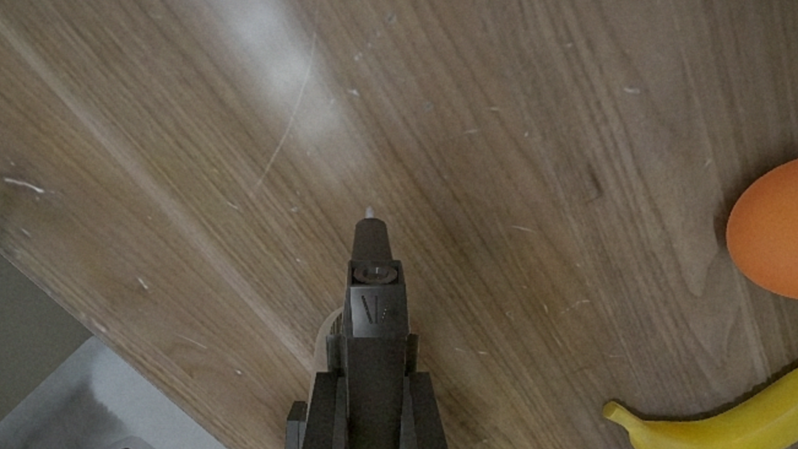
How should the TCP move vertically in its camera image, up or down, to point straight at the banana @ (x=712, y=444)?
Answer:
down
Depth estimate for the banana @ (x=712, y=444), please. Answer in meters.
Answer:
0.331 m
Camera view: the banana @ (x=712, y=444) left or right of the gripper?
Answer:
right
